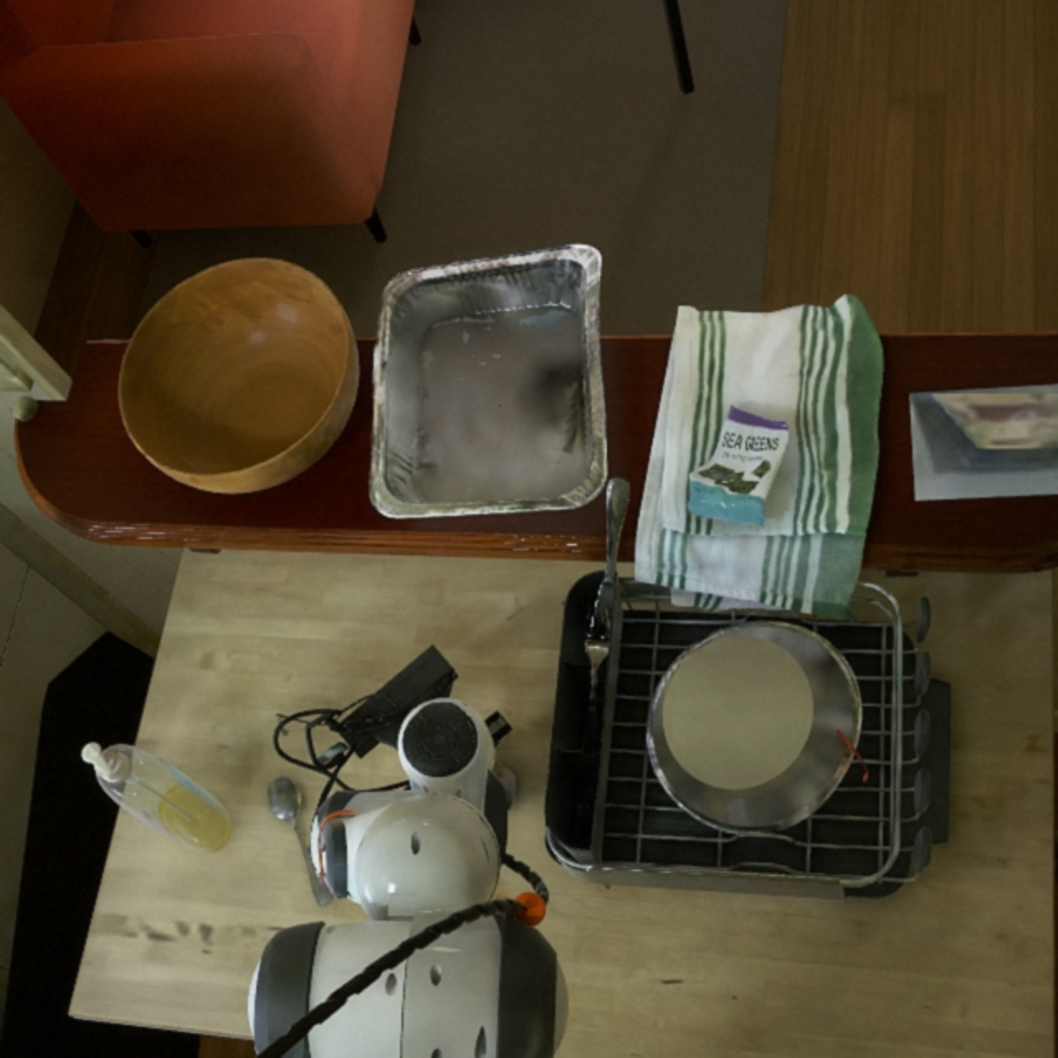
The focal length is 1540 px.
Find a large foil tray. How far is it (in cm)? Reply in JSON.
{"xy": [546, 442], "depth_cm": 172.9}
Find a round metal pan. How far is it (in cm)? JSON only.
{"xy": [784, 724], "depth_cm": 155.9}
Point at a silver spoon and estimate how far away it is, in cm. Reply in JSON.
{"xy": [286, 797], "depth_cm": 178.0}
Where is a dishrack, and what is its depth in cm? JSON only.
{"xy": [812, 881], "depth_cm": 149.8}
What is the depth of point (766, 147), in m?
3.159
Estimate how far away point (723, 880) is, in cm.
152.9
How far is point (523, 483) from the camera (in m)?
1.715
